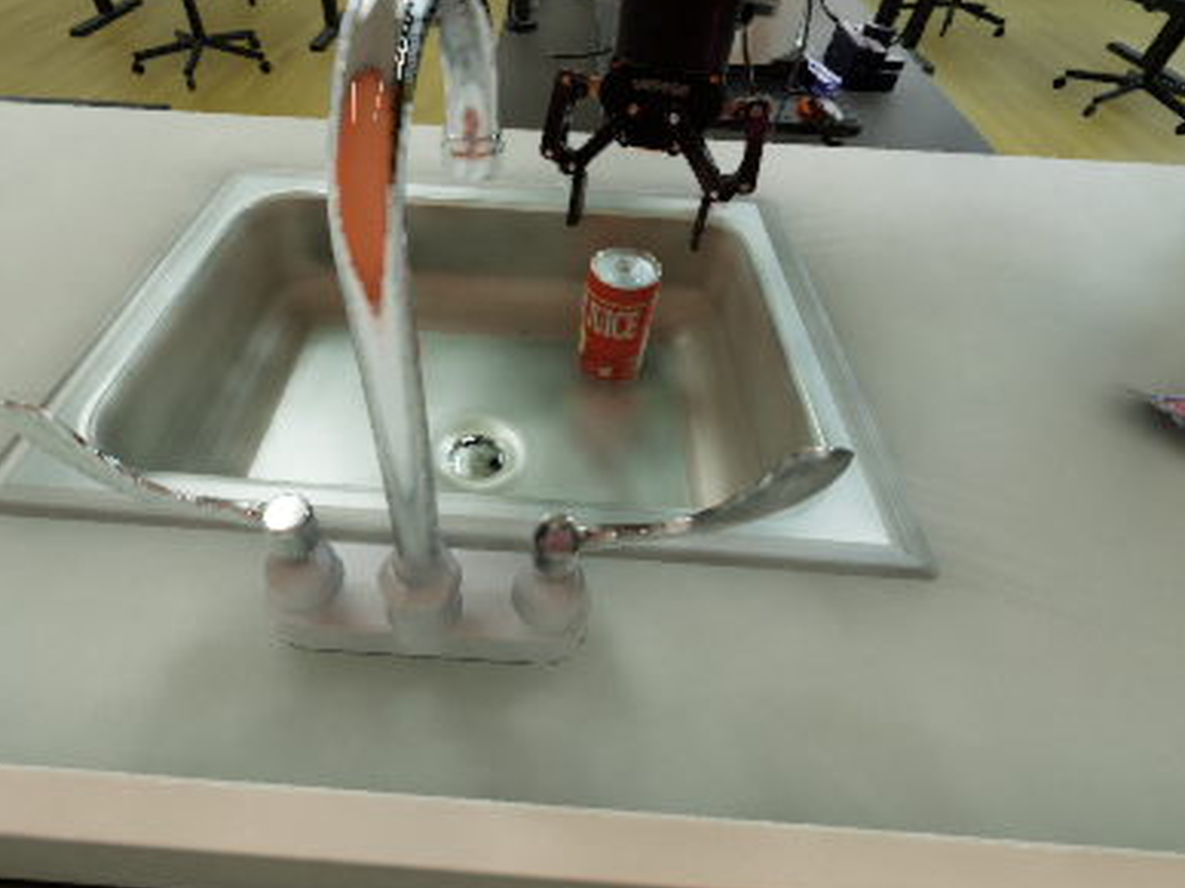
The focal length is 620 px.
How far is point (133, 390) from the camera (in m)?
0.39
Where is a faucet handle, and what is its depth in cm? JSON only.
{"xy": [286, 519], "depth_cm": 23.1}
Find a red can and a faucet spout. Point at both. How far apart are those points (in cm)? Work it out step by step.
Red can: pixel (613, 338), depth ≈ 49.7 cm
Faucet spout: pixel (372, 176), depth ≈ 12.2 cm
Gap across the image ≈ 10.8 cm
Depth gap = 49.7 - 12.2 = 37.5 cm
Total distance = sqrt(gap across the image^2 + depth gap^2) = sqrt(10.8^2 + 37.5^2) = 39.0 cm
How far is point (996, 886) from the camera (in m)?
0.13
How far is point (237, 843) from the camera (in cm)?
13.3
